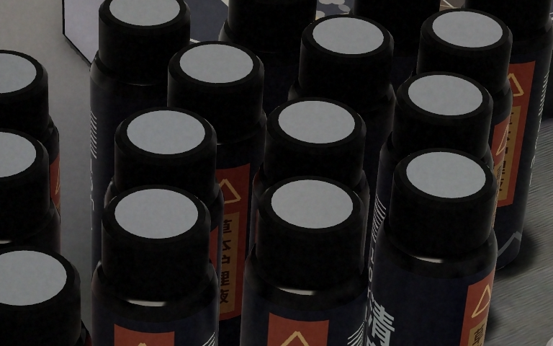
> How far off is the surface at x=275, y=179 from whoever took this picture (centimetres)? A rough figure will do. Answer in JSON.
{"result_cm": 49}
> Depth of the surface at x=134, y=135 from the viewer (centimetres)? A rough figure will do. Answer in JSON.
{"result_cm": 48}
> Tell me the distance from the viewpoint to the surface at x=462, y=12. Use centimetres. A rough figure will do. Answer in JSON.
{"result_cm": 54}
